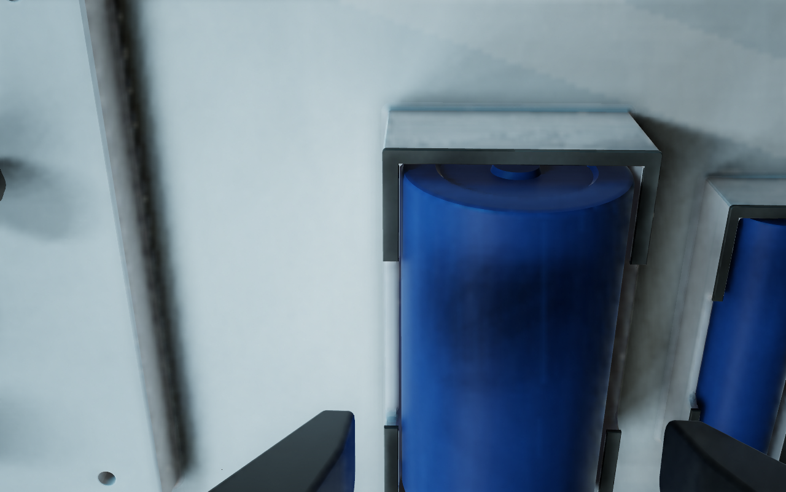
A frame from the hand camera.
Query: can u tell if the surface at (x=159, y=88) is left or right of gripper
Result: left
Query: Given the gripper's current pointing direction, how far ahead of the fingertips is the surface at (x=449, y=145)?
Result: 0.8 inches
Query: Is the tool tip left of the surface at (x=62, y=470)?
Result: no
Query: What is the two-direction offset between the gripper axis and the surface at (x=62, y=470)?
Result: left: 3.1 inches, down: 1.1 inches
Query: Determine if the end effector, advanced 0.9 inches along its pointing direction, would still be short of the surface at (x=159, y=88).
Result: yes
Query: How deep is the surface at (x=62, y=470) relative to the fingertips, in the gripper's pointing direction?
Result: 1.5 inches
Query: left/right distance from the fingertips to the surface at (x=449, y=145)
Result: left: 0.3 inches
